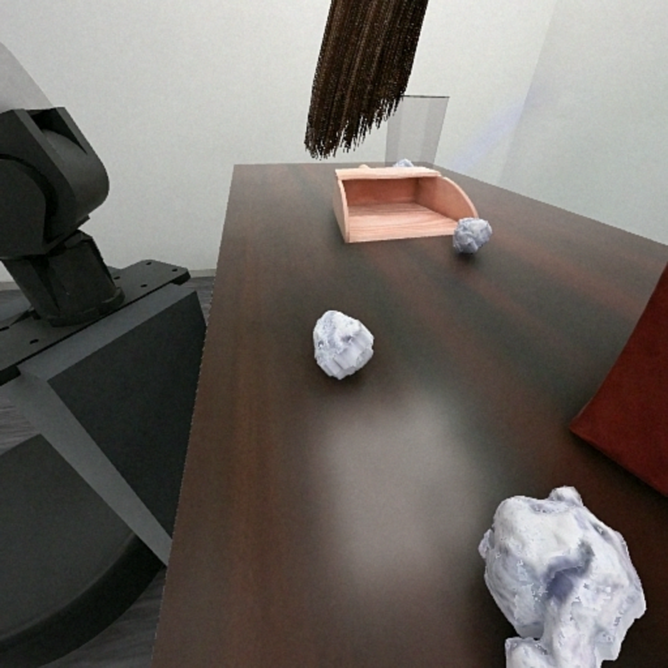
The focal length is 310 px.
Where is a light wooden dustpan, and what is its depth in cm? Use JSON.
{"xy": [362, 210], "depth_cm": 52.1}
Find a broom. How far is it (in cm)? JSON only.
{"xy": [362, 31], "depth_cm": 20.3}
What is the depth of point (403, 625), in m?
0.114
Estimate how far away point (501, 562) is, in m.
0.101
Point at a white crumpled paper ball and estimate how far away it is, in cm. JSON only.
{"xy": [564, 559], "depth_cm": 8.9}
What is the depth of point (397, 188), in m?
0.543
